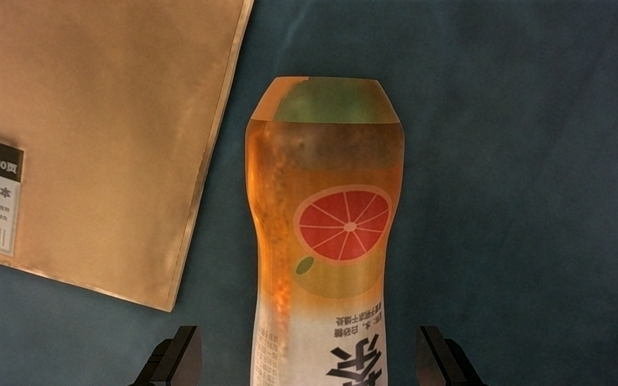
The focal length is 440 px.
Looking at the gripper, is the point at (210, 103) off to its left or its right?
left
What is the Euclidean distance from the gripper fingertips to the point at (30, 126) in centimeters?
16.5 cm
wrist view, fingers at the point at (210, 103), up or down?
up
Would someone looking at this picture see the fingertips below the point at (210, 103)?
yes
